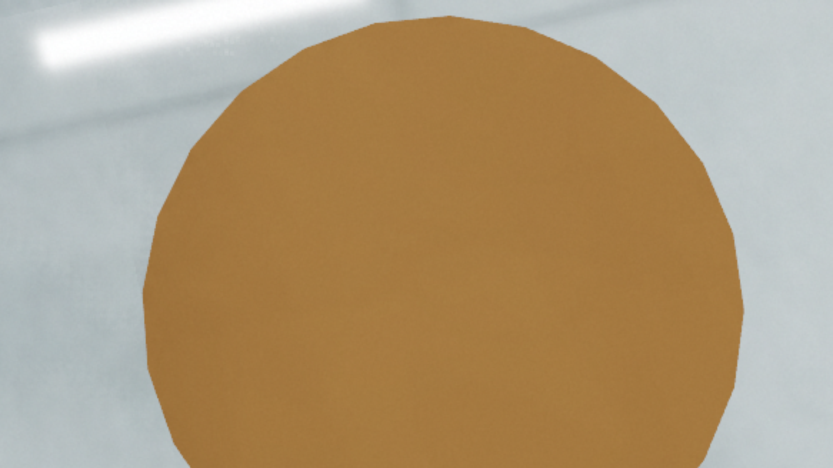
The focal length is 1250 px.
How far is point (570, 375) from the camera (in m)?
0.62
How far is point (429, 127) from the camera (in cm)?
63.8
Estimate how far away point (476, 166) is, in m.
0.64
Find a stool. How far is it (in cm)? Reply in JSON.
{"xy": [459, 241], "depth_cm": 62.9}
